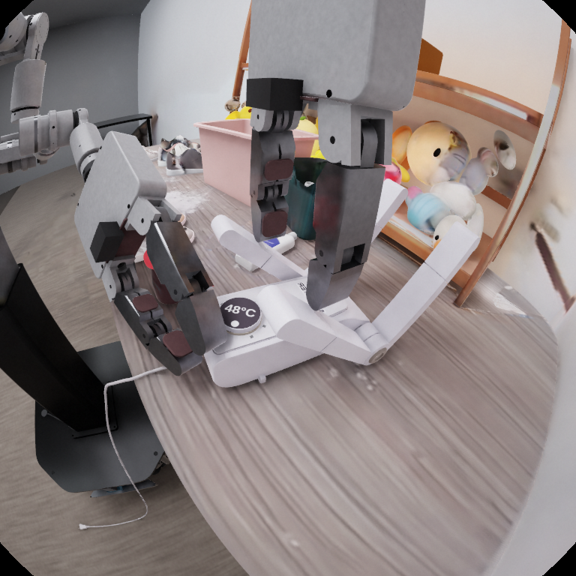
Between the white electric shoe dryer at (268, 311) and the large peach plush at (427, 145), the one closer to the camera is the white electric shoe dryer.
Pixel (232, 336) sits twenty-six centimetres from the camera.
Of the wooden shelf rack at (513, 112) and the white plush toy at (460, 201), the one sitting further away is the white plush toy.
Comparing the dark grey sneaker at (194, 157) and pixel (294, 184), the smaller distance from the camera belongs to pixel (294, 184).
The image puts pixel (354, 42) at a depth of nine centimetres.
